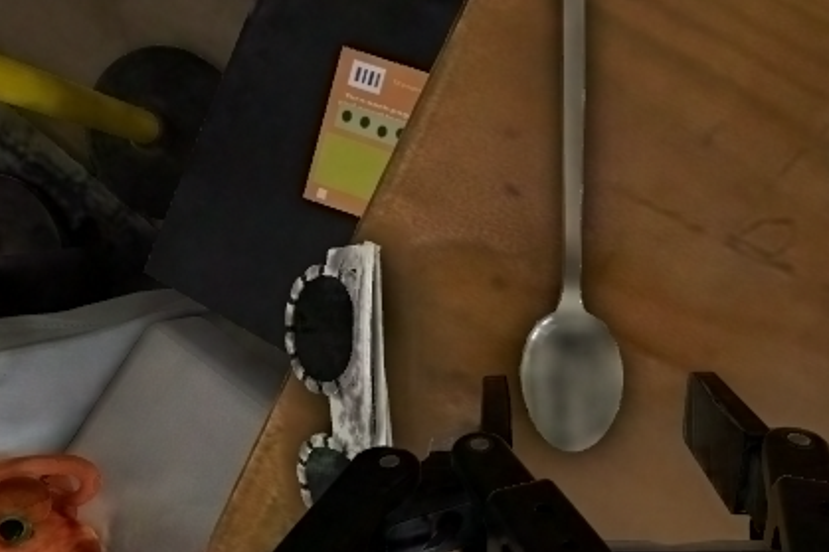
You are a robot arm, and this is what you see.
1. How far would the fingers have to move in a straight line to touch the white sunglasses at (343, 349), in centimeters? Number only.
8.7
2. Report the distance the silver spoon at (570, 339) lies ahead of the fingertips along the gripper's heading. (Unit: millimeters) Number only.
43
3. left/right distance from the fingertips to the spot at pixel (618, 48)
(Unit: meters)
0.011 to the right
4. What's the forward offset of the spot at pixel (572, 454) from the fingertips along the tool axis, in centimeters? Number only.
3.6
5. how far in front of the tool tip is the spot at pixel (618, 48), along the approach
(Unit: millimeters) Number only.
63
